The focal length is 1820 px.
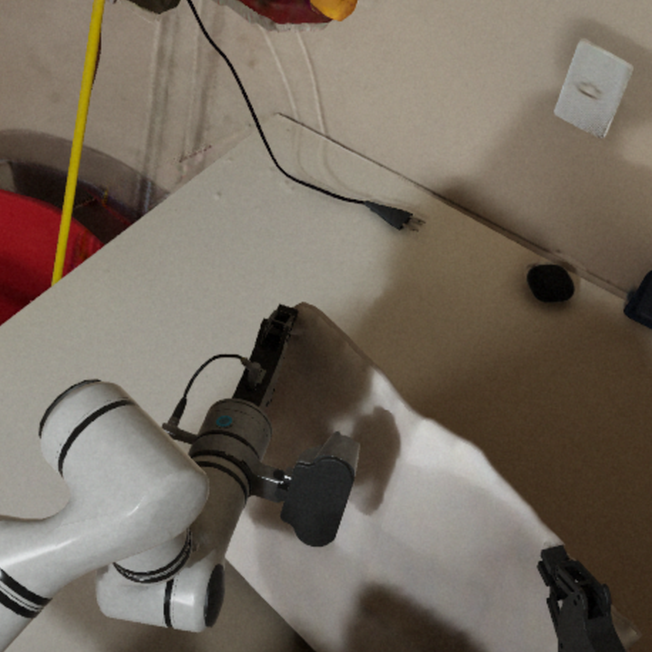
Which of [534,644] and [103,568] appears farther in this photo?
[534,644]

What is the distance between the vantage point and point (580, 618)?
1385 mm

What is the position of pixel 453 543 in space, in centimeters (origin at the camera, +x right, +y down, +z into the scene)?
(10.8, 18.3, 154.1)

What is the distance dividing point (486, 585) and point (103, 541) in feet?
1.661

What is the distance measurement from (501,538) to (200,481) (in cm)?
44.2

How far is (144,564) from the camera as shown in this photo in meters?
1.244

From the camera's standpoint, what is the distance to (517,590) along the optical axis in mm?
1521

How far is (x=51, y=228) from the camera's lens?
2419mm

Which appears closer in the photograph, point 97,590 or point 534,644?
point 97,590

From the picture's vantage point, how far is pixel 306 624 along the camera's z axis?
1.732 meters

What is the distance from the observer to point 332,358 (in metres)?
1.574

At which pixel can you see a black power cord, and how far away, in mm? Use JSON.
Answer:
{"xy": [402, 219], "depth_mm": 2269}

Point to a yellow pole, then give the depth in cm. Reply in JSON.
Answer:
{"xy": [81, 104], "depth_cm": 202.4}

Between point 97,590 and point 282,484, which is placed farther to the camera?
point 282,484

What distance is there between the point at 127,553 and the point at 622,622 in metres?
0.485

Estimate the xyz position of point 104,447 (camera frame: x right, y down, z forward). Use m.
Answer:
(-0.137, 0.076, 1.133)

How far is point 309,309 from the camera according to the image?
158.3cm

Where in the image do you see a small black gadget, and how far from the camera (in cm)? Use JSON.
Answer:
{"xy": [550, 278], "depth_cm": 220.8}

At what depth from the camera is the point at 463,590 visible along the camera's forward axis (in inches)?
61.30

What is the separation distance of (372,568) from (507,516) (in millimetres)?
171
